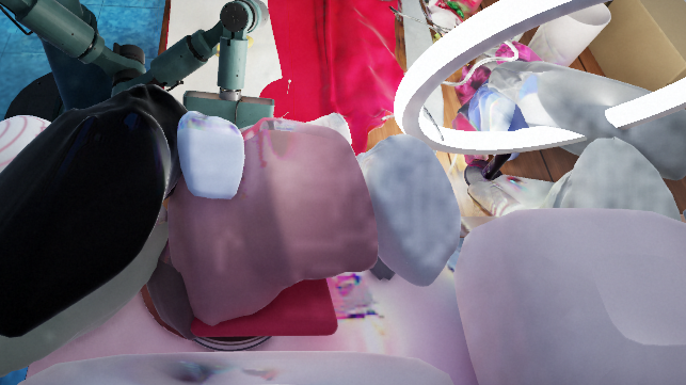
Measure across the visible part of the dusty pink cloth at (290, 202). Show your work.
Real span ≈ 24.3 cm
Endpoints: (169, 249), (363, 175)
Span in the image = √((363 − 169)² + (249 − 175)²) = 208 px
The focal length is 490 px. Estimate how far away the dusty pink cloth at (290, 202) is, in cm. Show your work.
Depth = focal length × real span / span in the image = 490 × 24.3 / 208 = 57.2 cm
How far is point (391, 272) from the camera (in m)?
0.713
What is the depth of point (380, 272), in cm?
70.4
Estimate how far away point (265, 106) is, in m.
0.818
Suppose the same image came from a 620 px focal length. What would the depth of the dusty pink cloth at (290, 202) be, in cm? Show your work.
Depth = focal length × real span / span in the image = 620 × 24.3 / 208 = 72.4 cm
